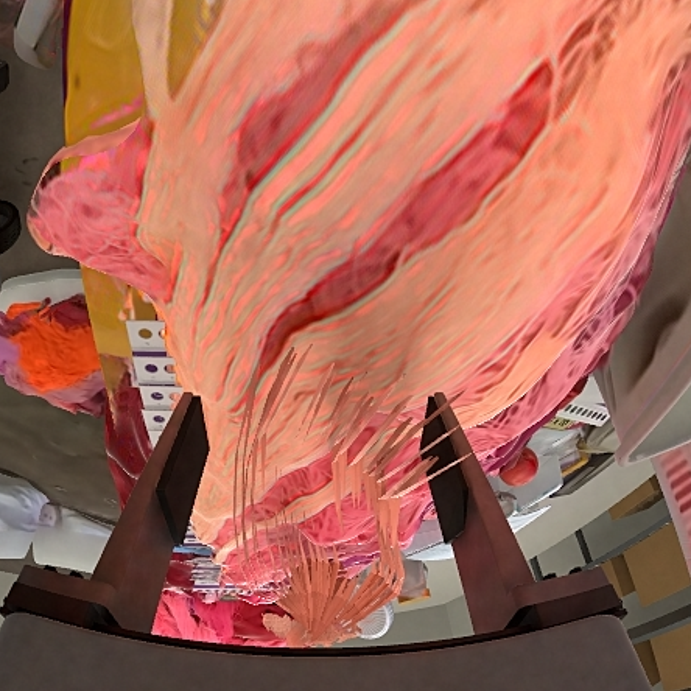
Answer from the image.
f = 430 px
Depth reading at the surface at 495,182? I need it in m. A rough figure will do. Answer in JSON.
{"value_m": 0.14}
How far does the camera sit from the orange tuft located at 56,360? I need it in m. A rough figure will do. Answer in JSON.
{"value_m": 0.83}
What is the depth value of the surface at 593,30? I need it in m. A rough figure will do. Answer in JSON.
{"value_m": 0.11}
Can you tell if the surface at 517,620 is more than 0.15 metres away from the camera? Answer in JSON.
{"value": false}
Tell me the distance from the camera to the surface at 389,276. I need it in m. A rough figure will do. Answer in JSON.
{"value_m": 0.17}
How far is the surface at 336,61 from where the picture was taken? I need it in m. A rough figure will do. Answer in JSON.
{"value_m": 0.13}
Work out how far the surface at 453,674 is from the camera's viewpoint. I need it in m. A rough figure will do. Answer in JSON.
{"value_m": 0.07}
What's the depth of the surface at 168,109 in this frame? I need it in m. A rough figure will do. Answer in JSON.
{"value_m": 0.17}
